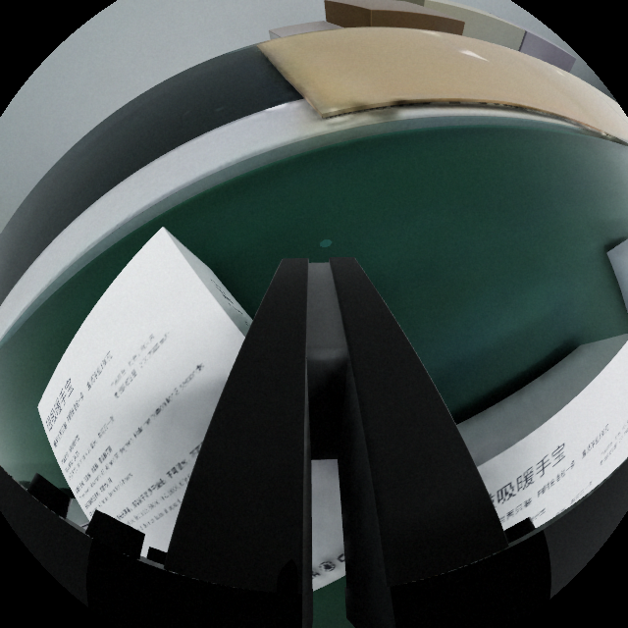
depth to the brown cardboard sheet @ 415,68 (centimeters) = 14.4
point 195,245 z-depth (centimeters) = 12.8
closer to camera (point 219,188 vs point 120,368) = point 120,368
